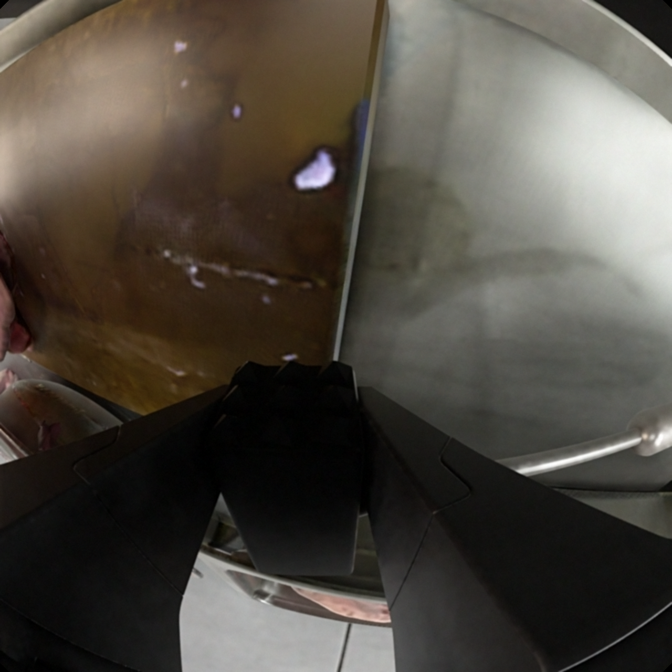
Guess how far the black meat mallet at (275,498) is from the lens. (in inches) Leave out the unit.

2.3

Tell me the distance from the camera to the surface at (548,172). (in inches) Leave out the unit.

3.6

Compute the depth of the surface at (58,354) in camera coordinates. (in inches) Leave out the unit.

7.4

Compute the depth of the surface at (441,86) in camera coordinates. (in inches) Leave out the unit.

3.3

